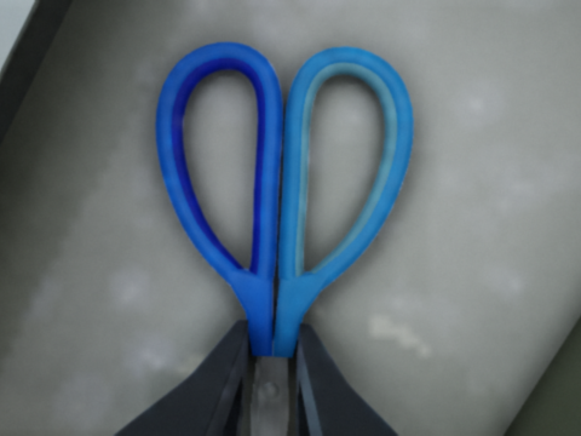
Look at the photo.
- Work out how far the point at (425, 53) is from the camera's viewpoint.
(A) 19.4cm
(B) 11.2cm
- (B) 11.2cm
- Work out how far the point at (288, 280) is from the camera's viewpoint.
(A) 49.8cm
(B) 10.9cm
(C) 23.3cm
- (B) 10.9cm
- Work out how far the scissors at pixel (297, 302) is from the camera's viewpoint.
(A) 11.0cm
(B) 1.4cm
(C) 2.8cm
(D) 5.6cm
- (A) 11.0cm
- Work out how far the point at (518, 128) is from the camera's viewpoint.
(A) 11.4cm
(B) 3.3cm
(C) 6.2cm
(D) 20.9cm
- (A) 11.4cm
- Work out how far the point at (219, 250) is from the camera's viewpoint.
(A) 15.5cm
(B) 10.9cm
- (B) 10.9cm
